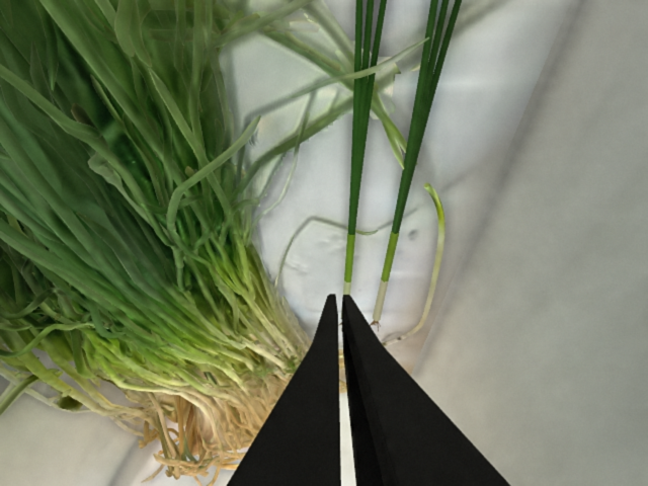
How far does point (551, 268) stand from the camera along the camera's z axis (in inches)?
4.30

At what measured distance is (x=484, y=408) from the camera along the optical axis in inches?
6.22

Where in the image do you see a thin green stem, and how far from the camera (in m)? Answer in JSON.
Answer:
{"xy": [436, 262], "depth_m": 0.176}

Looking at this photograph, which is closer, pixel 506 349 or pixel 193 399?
pixel 506 349

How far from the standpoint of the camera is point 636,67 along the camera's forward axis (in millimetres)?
79

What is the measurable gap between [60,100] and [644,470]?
275 mm

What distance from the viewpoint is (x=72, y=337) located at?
0.169 metres

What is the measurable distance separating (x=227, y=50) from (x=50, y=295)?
0.205 meters

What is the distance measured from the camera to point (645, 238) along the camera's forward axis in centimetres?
7.6

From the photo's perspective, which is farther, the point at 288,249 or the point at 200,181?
the point at 288,249

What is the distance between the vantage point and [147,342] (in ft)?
0.528

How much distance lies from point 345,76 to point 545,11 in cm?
9.5

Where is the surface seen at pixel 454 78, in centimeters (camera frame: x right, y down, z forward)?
(7.0, -8.9, 11.3)

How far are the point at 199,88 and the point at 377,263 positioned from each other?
16.8 cm

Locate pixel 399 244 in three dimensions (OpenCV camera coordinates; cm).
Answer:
(6.3, 0.1, 17.5)

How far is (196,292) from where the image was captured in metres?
0.169

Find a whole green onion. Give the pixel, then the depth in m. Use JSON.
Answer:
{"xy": [366, 89], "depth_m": 0.113}

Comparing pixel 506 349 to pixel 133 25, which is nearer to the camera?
pixel 133 25

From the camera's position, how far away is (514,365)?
0.431 feet
